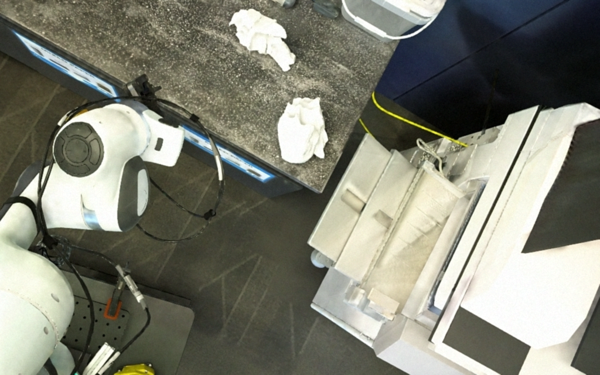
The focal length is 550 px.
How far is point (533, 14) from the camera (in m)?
1.356
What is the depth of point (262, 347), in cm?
211.0
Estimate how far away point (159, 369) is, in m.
1.244
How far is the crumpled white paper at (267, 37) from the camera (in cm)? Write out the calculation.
Real size ≈ 15.8 cm
Endpoints: (232, 17), (292, 52)
Apparent size = √((292 - 232)² + (52 - 17)²) = 69 px
Distance from the camera = focal length × real size / apparent size = 550 × 15.8 / 69 = 125.9 cm
